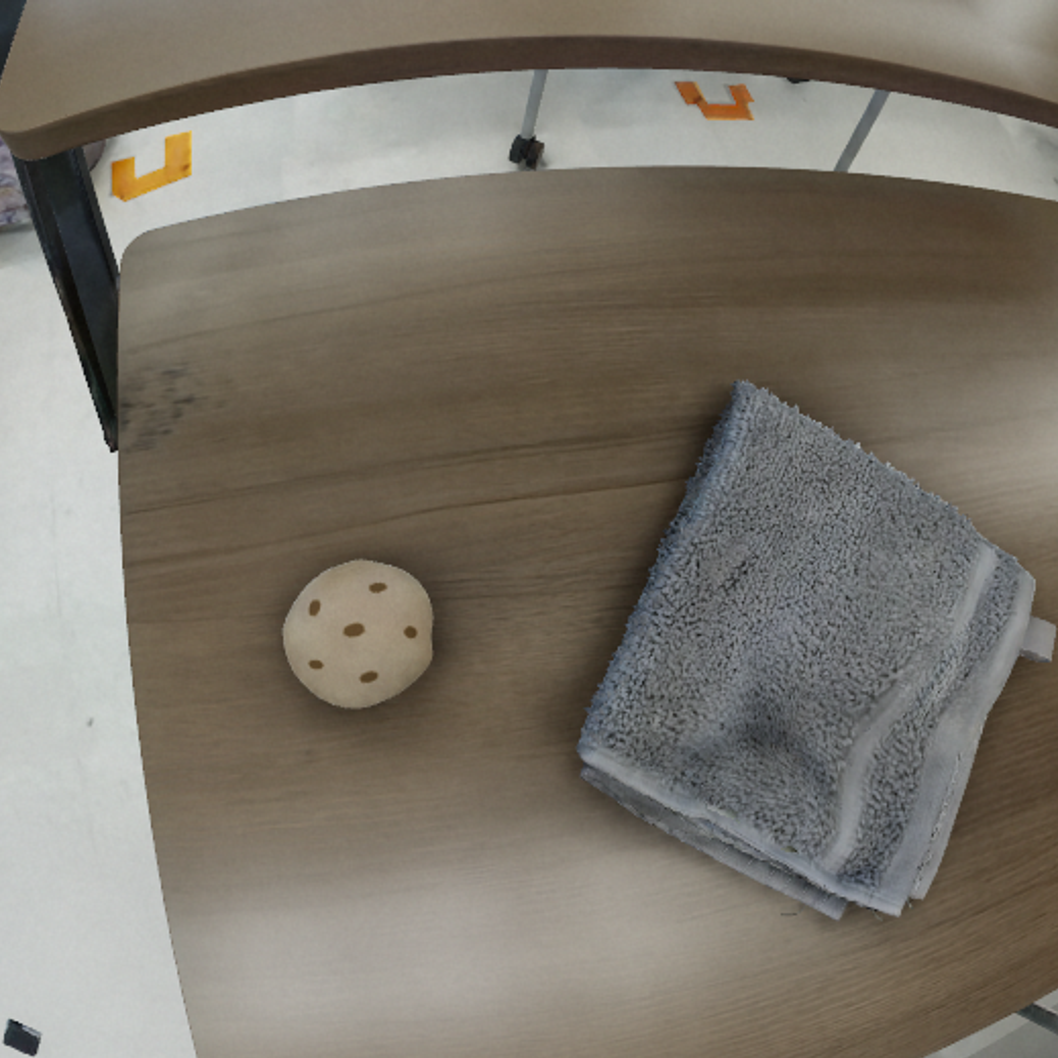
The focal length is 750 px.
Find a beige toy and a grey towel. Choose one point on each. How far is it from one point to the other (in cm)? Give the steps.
Beige toy: pixel (384, 641), depth ≈ 25.1 cm
Grey towel: pixel (847, 632), depth ≈ 25.6 cm
Gap in the image plane ≈ 17.5 cm
Depth gap = 25.6 - 25.1 = 0.5 cm
Total distance = √(gap in the image plane² + depth gap²) = √(17.5² + 0.5²) = 17.5 cm
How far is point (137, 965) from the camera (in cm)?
91.5
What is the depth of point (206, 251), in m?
0.32
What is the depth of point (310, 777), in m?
0.28
